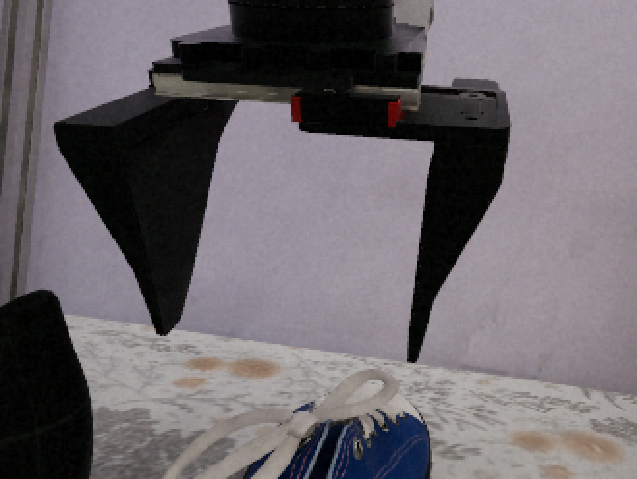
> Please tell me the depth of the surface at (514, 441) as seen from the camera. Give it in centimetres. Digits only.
35.2
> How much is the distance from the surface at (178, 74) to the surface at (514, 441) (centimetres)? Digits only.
31.5
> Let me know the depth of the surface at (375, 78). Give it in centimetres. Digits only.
14.5
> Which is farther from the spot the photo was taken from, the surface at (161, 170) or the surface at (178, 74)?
surface at (161, 170)
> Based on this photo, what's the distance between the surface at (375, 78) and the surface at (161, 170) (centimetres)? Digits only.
8.6
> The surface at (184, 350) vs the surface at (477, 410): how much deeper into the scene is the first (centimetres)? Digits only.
9.3
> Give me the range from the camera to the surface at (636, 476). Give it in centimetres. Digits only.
31.4
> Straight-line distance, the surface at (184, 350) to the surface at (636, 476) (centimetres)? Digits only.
35.3
